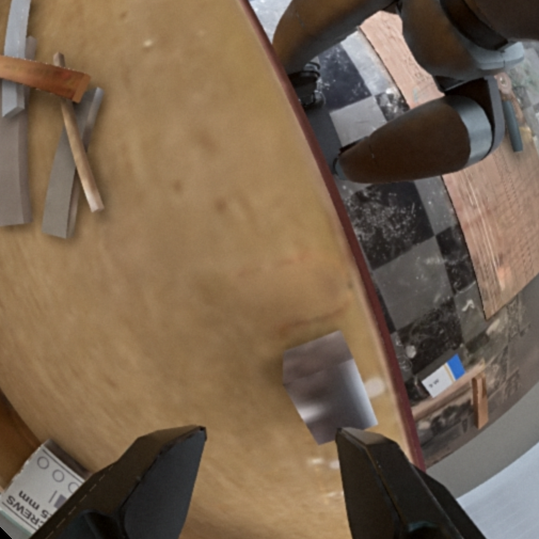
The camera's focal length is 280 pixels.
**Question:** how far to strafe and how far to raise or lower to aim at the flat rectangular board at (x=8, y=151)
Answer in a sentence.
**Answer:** Depth aside, aligning with the flat rectangular board at (x=8, y=151) needs a move of 18.9 cm to the left and 12.7 cm up.

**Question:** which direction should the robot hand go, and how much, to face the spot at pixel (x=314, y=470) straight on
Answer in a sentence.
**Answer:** The alignment correction needed for the spot at pixel (x=314, y=470) in the gripper's frame is 2.5 cm to the right and 11.4 cm down.

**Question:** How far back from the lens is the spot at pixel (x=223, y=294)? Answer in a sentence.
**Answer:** In camera coordinates, the spot at pixel (x=223, y=294) has a depth of 14.8 cm.

